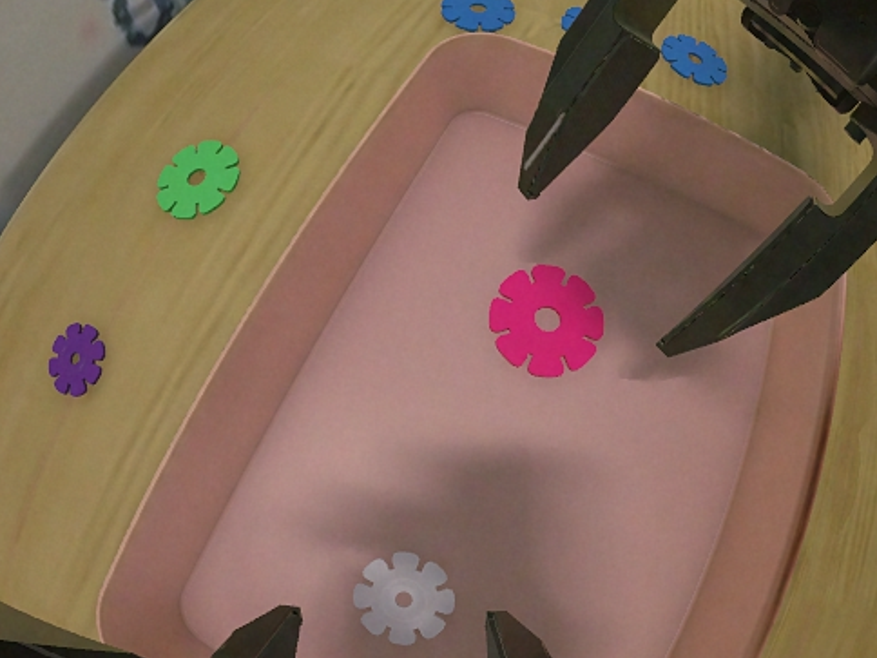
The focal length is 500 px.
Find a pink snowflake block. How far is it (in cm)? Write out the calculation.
Position in the image: (564, 298)
Opposite edges: (498, 297), (595, 346)
Span in pixels = sqrt((595 - 498)^2 + (346 - 297)^2) = 109 px
Real span: about 3.9 cm
Distance = focal length * real span / span in pixels = 500 * 3.9 / 109 = 17.9 cm
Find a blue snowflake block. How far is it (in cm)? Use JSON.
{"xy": [711, 62], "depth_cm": 23.9}
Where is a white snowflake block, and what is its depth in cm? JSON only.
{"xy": [379, 617], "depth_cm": 12.9}
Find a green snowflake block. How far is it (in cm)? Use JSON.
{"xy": [221, 158], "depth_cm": 20.3}
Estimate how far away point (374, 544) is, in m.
0.141
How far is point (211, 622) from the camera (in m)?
0.126
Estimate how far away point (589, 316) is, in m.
0.173
